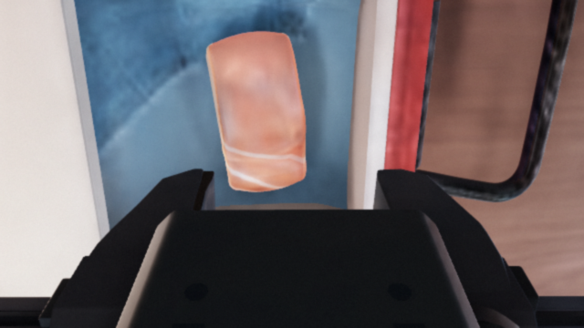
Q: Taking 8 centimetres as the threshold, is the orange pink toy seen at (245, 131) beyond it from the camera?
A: yes
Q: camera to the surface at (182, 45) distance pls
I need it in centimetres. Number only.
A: 18.0
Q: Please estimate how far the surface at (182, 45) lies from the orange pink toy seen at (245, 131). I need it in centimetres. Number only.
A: 3.9
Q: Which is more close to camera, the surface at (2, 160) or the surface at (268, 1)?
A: surface at (2, 160)
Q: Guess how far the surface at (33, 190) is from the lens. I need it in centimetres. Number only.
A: 14.3
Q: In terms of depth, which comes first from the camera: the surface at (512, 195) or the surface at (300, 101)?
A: surface at (300, 101)
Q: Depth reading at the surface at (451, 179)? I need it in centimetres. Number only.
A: 20.5
